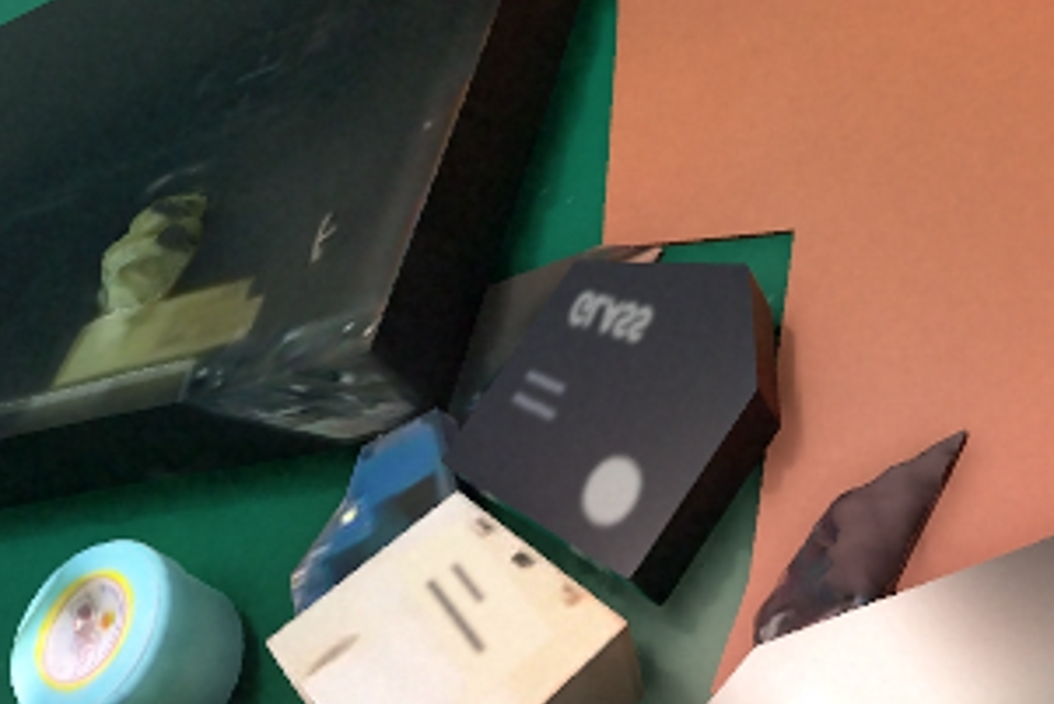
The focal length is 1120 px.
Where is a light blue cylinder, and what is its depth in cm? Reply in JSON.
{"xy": [127, 677], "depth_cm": 27.4}
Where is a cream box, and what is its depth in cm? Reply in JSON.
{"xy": [527, 684], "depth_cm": 22.5}
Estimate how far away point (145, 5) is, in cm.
45.9
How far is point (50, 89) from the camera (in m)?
0.457
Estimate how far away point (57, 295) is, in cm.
36.9
